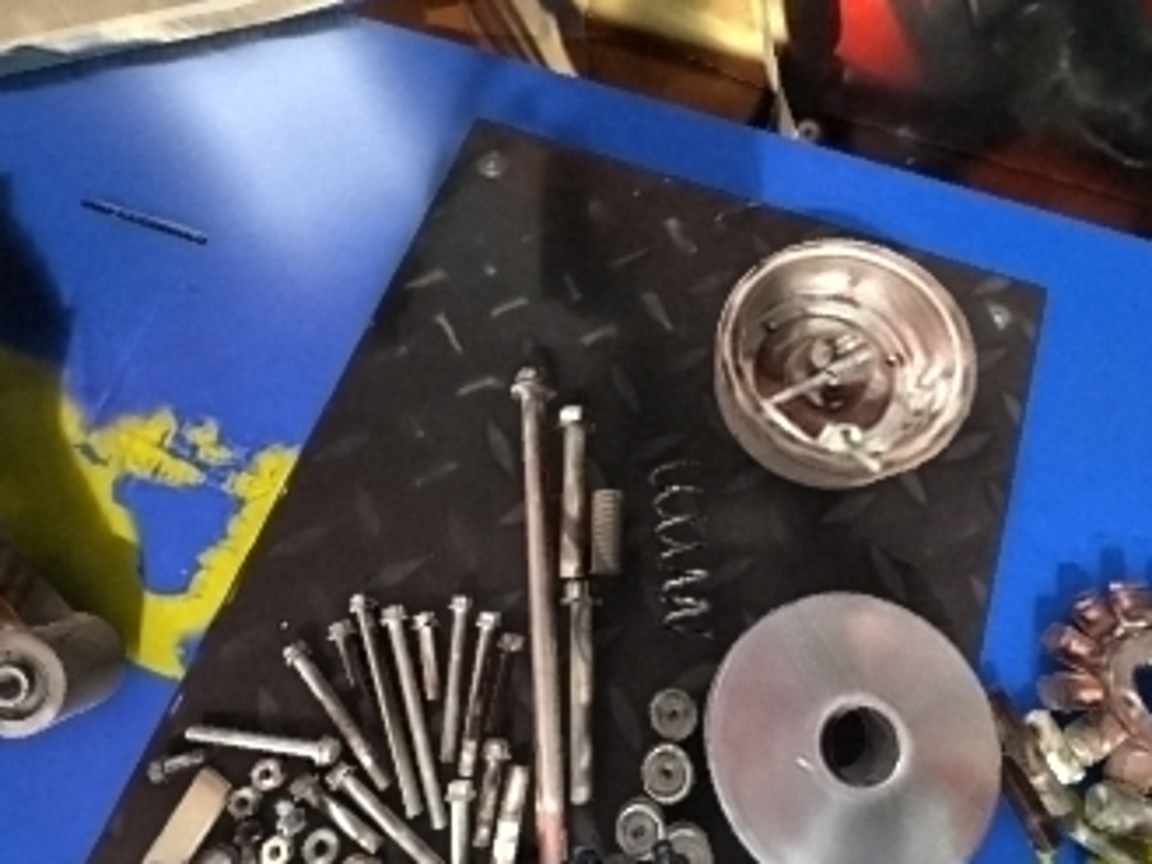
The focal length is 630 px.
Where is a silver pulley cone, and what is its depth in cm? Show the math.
Pixel: (926, 771)
Endpoints: (725, 815), (983, 686)
Size in pixels = sqrt((983 - 725)^2 + (815 - 686)^2) = 288 px
Actual size ≈ 11.1 cm
Distance = focal length * actual size / size in pixels = 630 * 11.1 / 288 = 24.3 cm
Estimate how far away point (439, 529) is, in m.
0.283
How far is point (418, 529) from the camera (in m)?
0.283
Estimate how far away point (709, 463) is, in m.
0.294
